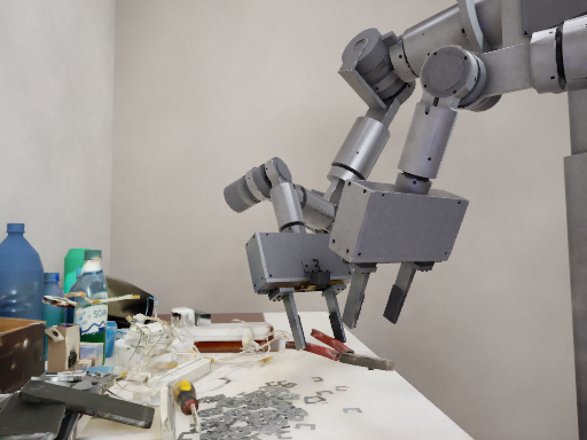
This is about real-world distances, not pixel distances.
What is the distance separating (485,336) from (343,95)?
1097mm

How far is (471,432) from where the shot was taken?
5.568 feet

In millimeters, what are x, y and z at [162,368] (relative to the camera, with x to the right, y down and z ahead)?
(-250, 283, 847)

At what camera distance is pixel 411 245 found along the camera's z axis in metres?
0.52

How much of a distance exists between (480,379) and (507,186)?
2.519 ft

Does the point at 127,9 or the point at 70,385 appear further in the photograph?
the point at 127,9

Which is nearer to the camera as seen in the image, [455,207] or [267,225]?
[455,207]

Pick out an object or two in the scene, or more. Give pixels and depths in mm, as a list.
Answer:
- black slab [49,394]: 553 mm
- red handled pliers [358,360]: 563 mm

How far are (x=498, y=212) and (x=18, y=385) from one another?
1667 mm

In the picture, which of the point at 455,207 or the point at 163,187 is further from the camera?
the point at 163,187

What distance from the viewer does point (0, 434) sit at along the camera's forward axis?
1.469 feet

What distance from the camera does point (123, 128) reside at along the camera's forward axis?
5.600 ft

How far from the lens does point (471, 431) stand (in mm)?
1698

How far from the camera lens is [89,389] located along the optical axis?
2.142 ft

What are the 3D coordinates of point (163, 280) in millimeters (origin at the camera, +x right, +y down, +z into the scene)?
(-490, 227, 1672)

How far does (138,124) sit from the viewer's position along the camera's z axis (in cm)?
171.2

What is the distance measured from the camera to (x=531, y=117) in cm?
180.9

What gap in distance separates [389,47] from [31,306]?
960 mm
